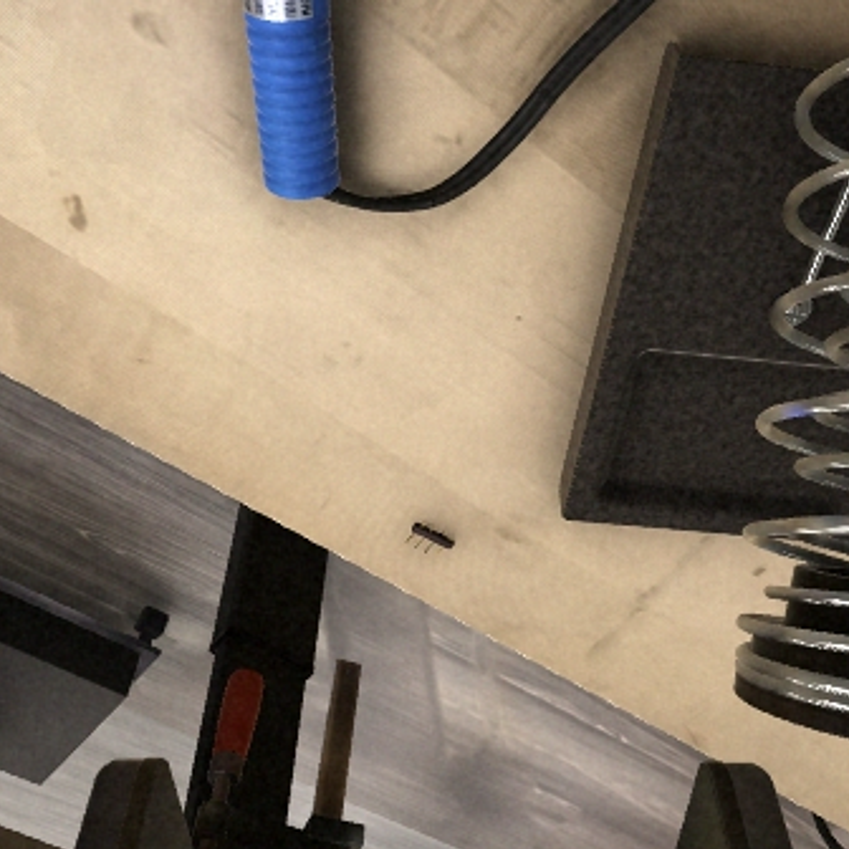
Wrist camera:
The approach-axis offset between the TCP and the blue soldering iron at column 284, row 117 is 137 mm.
The Euclidean distance from the gripper fingertips to the soldering iron holder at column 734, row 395 is 170 mm.
The lateral offset of the blue soldering iron at column 284, row 117 from the gripper fingertips is 31 mm left.
The range from the camera to point column 524, row 375 is 261 mm.
